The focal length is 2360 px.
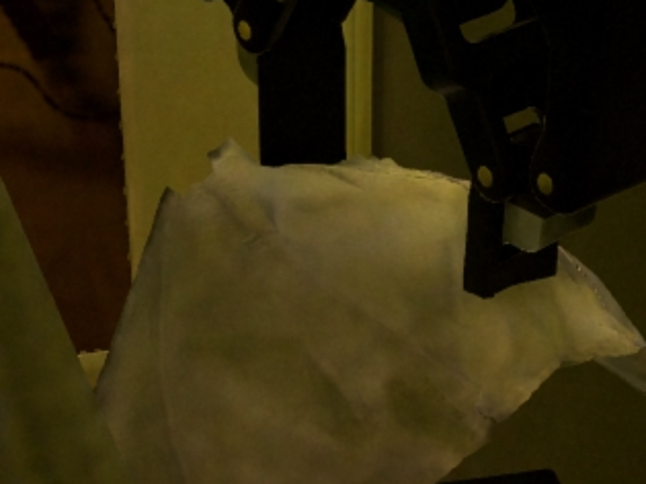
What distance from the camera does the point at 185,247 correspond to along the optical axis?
53.9cm

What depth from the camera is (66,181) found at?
5.250ft

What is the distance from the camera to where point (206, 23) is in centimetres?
155.5

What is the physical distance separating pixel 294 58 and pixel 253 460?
3.86 inches

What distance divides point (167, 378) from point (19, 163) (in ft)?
3.503

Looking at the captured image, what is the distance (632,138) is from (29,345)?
0.632ft

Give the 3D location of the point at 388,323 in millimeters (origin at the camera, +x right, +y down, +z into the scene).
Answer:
(14, 17, 507)

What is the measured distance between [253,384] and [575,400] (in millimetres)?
719

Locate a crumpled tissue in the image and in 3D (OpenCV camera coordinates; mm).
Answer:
(224, 349), at (-22, 24, 525)

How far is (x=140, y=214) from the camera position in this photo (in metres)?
1.626

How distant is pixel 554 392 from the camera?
1254mm

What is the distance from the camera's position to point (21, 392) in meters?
0.303

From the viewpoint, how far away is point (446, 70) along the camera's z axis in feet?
1.580

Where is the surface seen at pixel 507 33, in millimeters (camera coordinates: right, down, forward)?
(38, -43, 488)

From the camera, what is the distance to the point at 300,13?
548 mm
